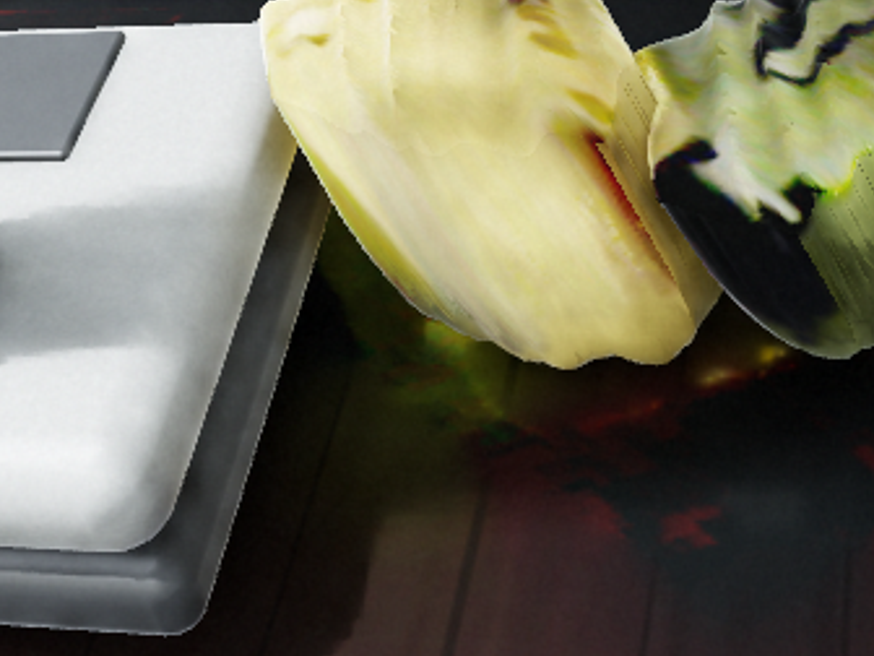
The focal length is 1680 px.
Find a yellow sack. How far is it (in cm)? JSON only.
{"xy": [443, 154], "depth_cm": 108.6}
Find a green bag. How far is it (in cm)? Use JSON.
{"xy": [797, 162], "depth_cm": 107.7}
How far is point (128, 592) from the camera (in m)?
1.03
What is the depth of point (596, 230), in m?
1.11
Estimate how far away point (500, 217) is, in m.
1.11
